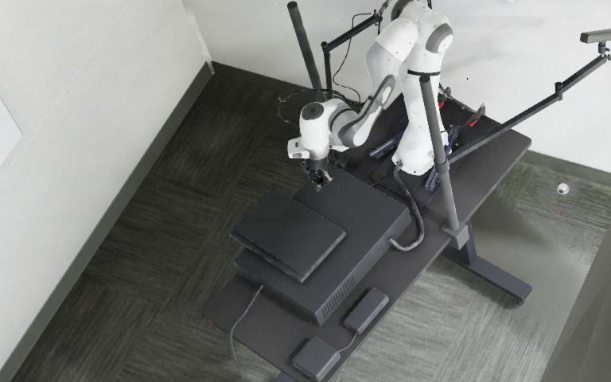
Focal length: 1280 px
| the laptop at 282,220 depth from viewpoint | 4.37 meters |
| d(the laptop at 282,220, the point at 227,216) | 1.33 meters |
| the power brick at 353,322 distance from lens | 4.17 meters |
